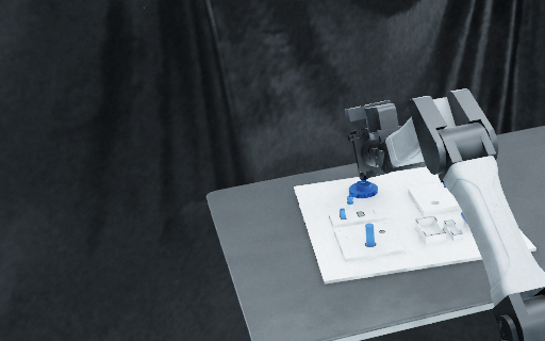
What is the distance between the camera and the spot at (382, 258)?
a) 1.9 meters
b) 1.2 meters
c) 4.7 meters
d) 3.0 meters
b

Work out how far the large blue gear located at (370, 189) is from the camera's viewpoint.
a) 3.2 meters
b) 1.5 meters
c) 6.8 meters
b

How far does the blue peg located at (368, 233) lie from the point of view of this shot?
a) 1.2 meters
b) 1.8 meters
a

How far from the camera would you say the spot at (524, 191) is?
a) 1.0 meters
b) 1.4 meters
b

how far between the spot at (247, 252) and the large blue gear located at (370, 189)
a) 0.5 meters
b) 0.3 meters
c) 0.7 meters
b

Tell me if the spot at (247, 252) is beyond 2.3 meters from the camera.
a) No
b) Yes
a

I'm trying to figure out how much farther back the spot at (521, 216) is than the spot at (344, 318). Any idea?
0.2 meters

